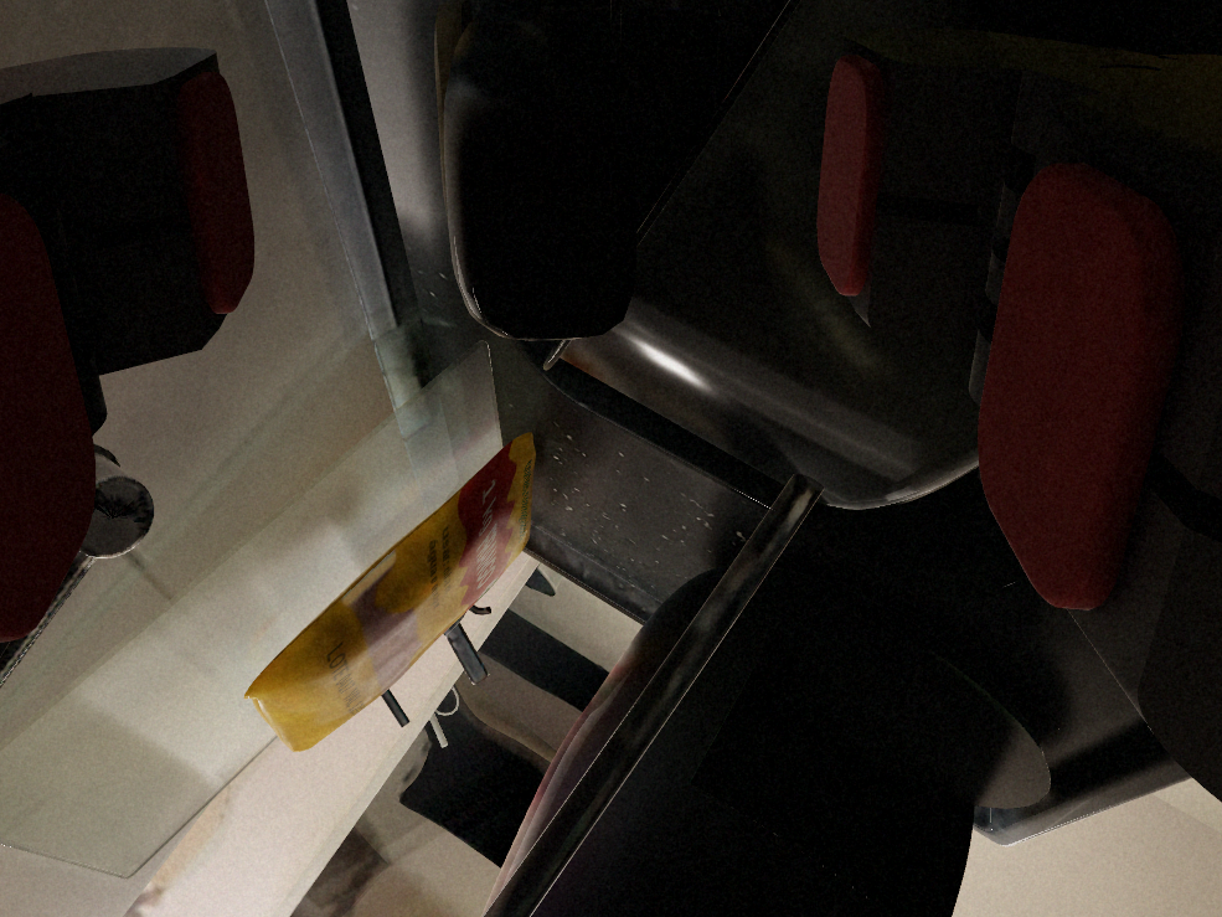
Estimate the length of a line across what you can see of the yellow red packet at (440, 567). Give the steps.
Physical span ~ 23.6 cm
Endpoints: (273, 729), (533, 479)
Span in the image = sqrt((533 - 273)**2 + (729 - 479)**2) = 361 px
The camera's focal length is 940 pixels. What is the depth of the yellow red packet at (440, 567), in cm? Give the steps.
Depth = focal length * physical span / span in the image = 940 * 23.6 / 361 = 61.5 cm
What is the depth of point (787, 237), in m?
0.220
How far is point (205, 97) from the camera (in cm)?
13.5
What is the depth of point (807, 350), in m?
0.235
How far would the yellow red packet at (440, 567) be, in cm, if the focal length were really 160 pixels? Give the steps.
Depth = focal length * physical span / span in the image = 160 * 23.6 / 361 = 10.5 cm
